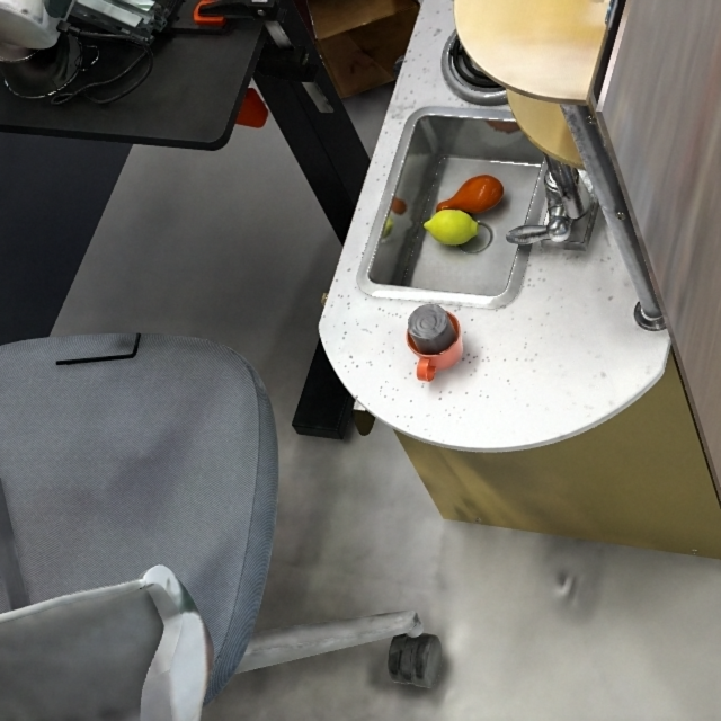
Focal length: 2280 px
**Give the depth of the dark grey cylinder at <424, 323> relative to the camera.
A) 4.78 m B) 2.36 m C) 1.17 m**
B)

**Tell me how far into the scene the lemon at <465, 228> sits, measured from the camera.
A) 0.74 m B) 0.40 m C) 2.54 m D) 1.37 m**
C)

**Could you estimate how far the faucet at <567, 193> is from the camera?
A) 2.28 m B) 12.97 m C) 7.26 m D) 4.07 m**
A)

